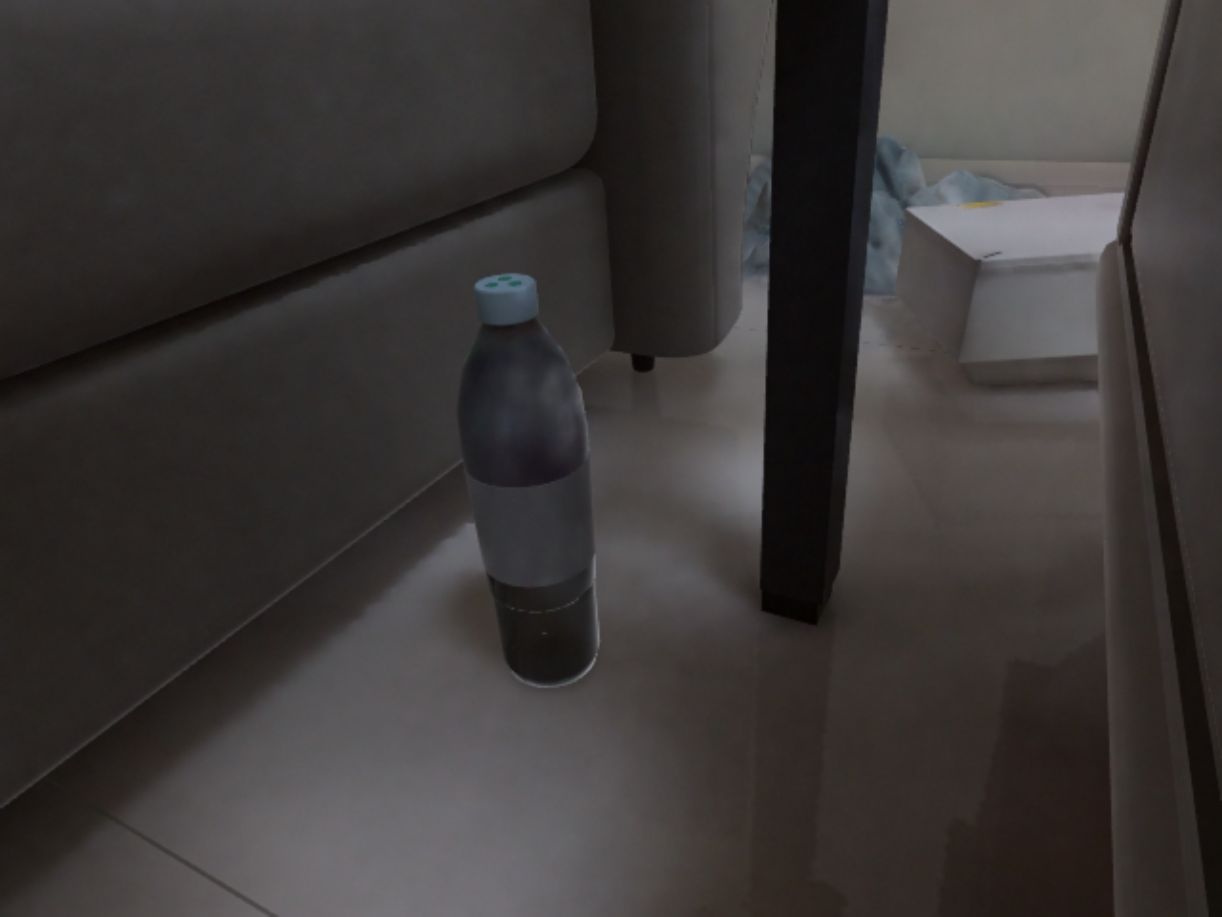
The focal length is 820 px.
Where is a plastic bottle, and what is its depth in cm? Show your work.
Position in the image: (554, 574)
Endpoints: (471, 510), (591, 497)
Size in pixels = √((591 - 471)² + (510 - 497)²) = 121 px
Actual size ≈ 6.6 cm
Distance = focal length · actual size / size in pixels = 820 · 6.6 / 121 = 44.7 cm
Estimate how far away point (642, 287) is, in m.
0.739
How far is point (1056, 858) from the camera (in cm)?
38.9
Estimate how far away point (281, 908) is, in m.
0.393
